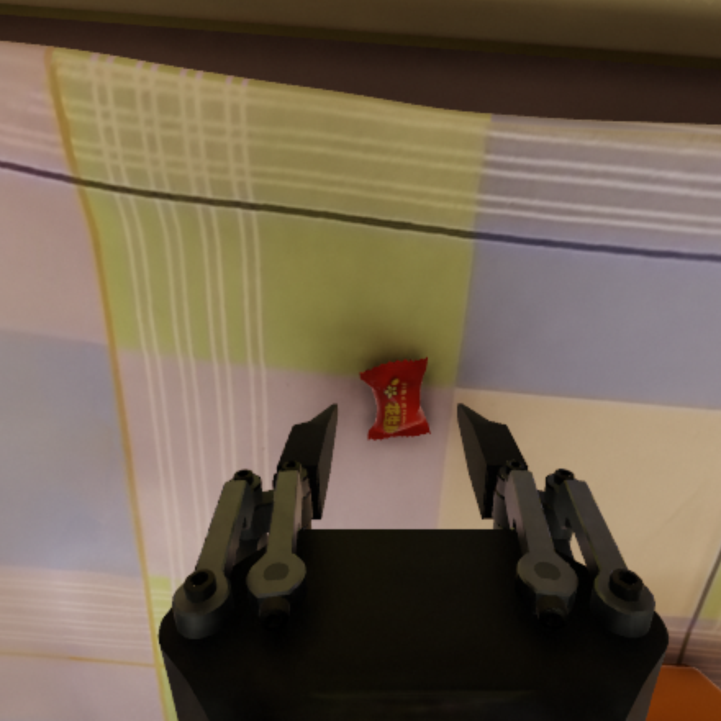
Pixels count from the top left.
What lateral offset do the fingertips have to make up to be aligned with point (176, 323) (m)?
=> Left by 0.102 m.
If we only count the gripper's forward direction, how far is point (176, 323) from the fingertips (m)?
=> 0.023 m.
how much the gripper must go left-right, up-down and front-back for touching point (169, 249) (m)?
=> Left by 0.100 m, up by 0.067 m and forward by 0.023 m.
In the wrist camera's image, what's the vertical gap between point (176, 323) and the gripper's pointing direction (m)?
=> Up by 0.034 m.
